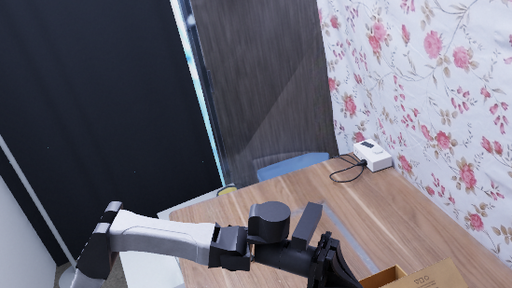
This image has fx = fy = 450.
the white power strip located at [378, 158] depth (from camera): 1.42 metres.
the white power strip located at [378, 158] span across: 0.10 metres.
